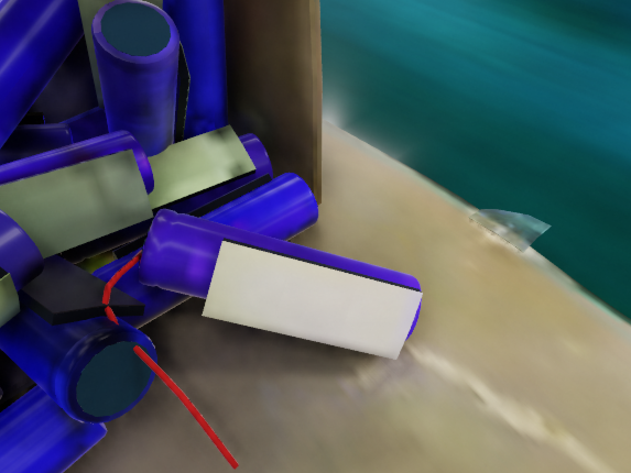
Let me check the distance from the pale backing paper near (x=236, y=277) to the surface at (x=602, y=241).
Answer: Approximately 13.3 cm
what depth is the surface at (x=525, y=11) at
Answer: Approximately 28.7 cm
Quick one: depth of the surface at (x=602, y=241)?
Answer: Approximately 16.4 cm
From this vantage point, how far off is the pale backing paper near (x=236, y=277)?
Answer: Approximately 10.5 cm
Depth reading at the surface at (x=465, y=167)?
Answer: Approximately 19.1 cm
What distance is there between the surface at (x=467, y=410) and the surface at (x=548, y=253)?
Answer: Approximately 7.3 cm
